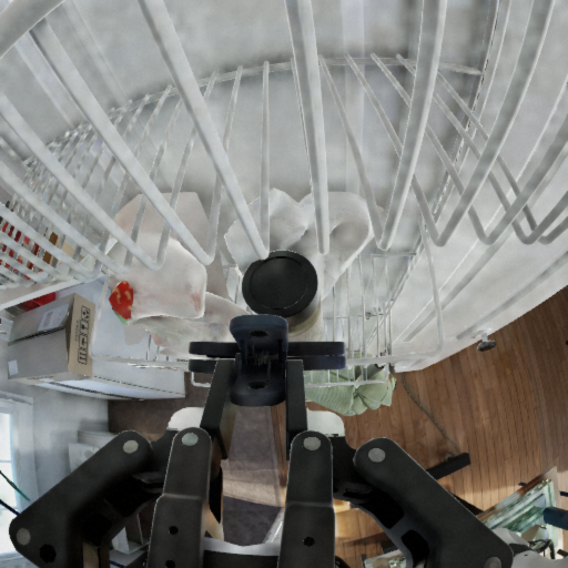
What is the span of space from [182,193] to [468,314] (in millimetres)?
561

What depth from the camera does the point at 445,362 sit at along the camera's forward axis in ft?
4.390

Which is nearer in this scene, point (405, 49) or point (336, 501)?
point (405, 49)

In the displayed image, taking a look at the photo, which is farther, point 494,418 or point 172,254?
point 494,418

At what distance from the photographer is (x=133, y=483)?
0.234 ft

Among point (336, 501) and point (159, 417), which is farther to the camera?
point (159, 417)

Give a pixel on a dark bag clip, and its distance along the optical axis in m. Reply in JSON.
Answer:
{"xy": [259, 374], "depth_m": 0.120}

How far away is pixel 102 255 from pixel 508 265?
1.411 ft

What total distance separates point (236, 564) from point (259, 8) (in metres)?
0.195

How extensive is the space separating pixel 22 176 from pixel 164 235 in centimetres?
22.2

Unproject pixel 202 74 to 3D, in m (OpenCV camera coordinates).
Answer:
(-0.044, -0.112, 0.117)

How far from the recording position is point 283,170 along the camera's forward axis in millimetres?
186

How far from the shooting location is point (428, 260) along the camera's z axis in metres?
0.192

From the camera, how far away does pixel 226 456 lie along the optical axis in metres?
0.087

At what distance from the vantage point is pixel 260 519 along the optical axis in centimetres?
111.8

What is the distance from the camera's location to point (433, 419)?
1.219 meters

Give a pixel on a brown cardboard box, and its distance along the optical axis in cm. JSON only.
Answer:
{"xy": [48, 358], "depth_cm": 69.4}

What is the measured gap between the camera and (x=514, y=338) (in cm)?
129.5

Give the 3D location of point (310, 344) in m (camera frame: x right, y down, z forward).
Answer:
(0.013, 0.030, 0.137)
